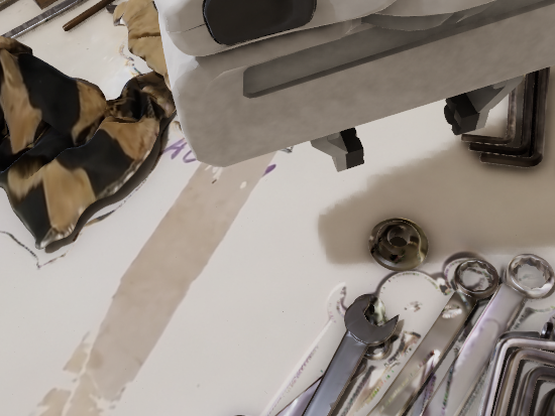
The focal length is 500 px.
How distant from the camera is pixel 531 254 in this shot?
308 mm

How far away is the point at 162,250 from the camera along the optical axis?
36.9 centimetres

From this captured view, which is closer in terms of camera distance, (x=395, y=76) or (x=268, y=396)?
(x=395, y=76)

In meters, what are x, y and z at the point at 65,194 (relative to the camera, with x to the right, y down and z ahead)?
(-0.162, -0.010, 0.377)

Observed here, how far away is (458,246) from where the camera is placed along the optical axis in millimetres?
330

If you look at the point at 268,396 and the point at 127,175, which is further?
the point at 127,175

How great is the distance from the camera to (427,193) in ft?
1.158

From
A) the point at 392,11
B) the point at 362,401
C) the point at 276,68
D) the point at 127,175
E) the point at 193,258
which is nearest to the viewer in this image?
the point at 392,11

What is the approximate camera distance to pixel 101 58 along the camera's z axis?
48.8 cm

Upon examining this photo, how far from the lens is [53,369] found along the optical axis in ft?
1.112

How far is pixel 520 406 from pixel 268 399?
0.139 m

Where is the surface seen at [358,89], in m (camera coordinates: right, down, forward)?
(0.032, -0.047, 0.194)

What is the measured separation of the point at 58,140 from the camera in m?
0.385

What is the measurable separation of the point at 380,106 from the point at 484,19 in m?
0.049

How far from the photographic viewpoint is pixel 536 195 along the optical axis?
0.338 metres

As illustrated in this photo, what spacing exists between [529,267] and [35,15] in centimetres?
54.4

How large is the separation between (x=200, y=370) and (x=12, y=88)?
262 millimetres
